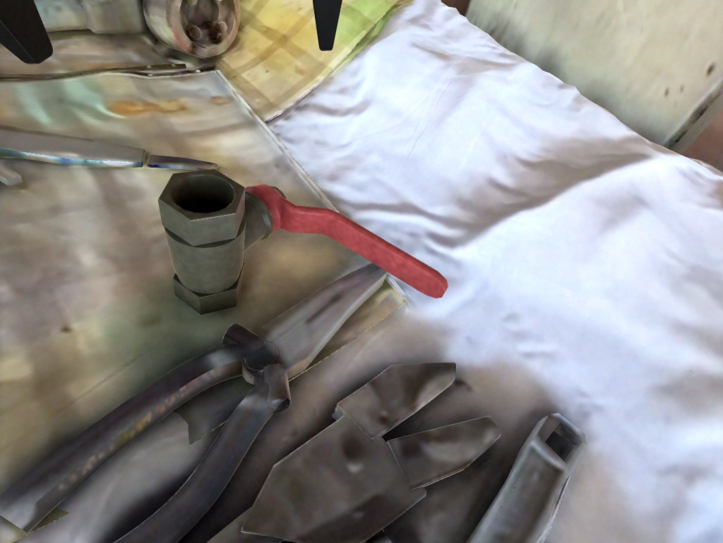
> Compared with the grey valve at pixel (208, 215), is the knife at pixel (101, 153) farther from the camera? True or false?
true
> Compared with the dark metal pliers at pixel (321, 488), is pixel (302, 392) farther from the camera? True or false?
true
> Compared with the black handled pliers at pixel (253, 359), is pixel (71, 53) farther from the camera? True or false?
true
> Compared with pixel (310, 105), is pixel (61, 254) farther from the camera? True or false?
false
